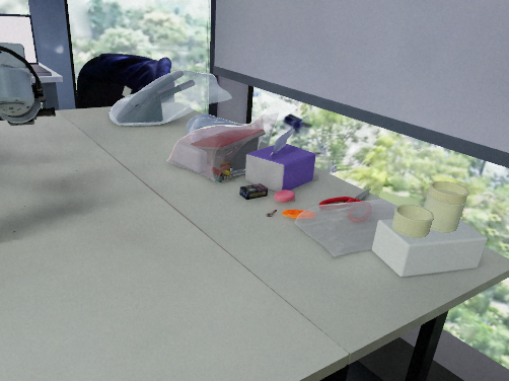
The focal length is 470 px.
Q: the clear plastic bag @ (199, 87) vs the white box @ (423, 258), which is further away
A: clear plastic bag
Q: Edge to edge, how wide is the clear plastic bag @ (199, 87) in cm? Just the number.
A: 13.1
Q: Now find how far the clear plastic bag @ (199, 87) is from the white box @ (423, 258). [cm] Just the number.
A: 92.7
